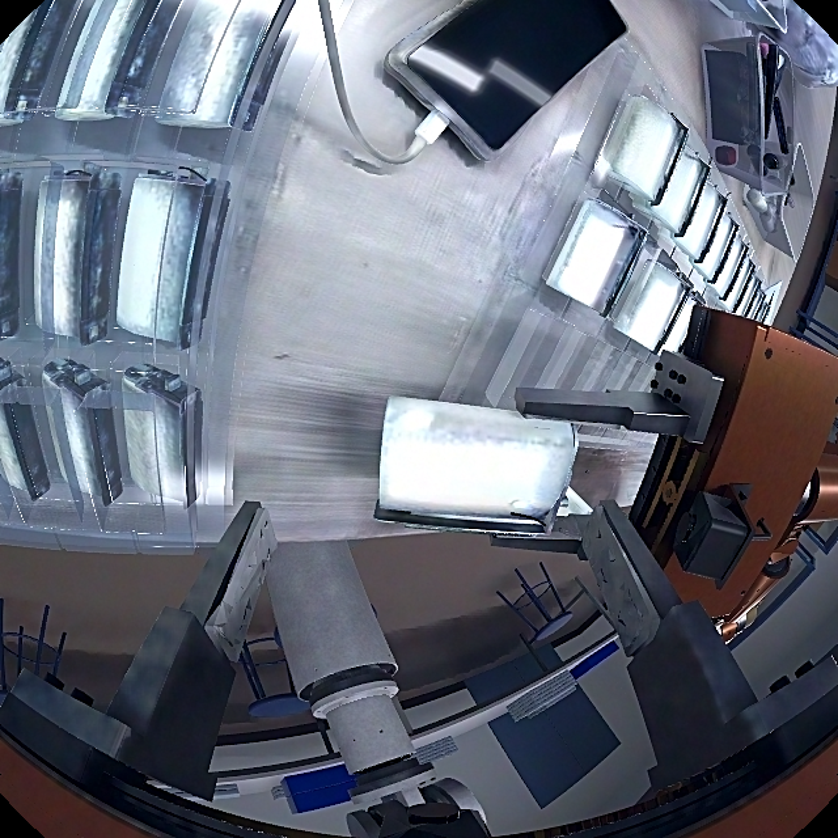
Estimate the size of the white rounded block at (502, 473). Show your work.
Physical span: about 6.8 cm
Edge pixels: (381, 459), (569, 482)
Span in the image = sqrt((569 - 381)^2 + (482 - 459)^2) = 189 px
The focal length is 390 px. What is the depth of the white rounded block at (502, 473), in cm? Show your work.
Depth = focal length * physical span / span in the image = 390 * 6.8 / 189 = 14.0 cm
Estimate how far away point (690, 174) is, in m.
0.20
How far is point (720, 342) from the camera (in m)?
0.12
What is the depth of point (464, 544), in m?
1.92
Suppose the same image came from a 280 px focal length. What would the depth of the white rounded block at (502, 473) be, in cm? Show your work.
Depth = focal length * physical span / span in the image = 280 * 6.8 / 189 = 10.1 cm
